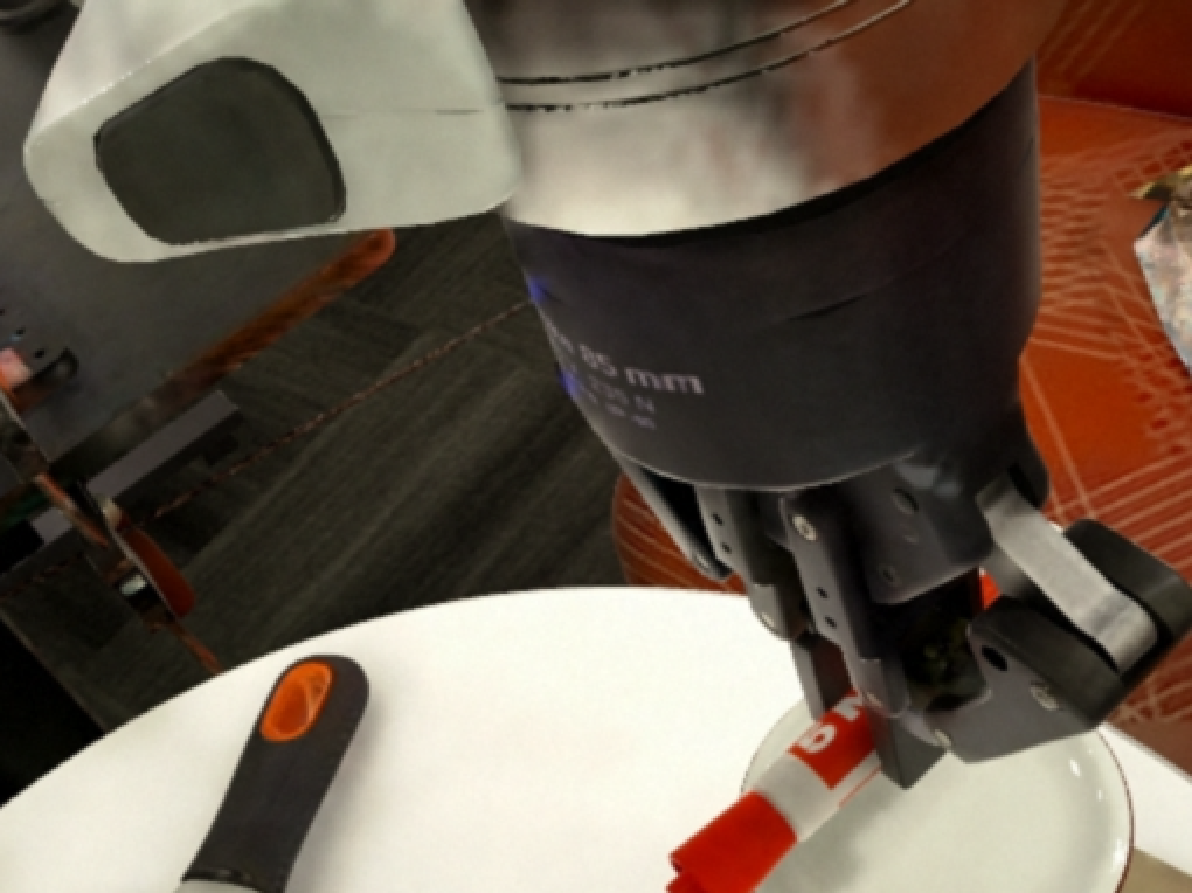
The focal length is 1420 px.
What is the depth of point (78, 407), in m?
0.638
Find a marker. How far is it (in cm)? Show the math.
Pixel: (828, 772)
Opposite edges: (799, 736), (853, 794)
Size in pixels = √((853 − 799)² + (794 − 736)²) = 79 px
Actual size ≈ 1.7 cm
Depth = focal length × actual size / size in pixels = 1420 × 1.7 / 79 = 30.6 cm
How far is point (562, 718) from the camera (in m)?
0.506
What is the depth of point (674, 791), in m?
0.474
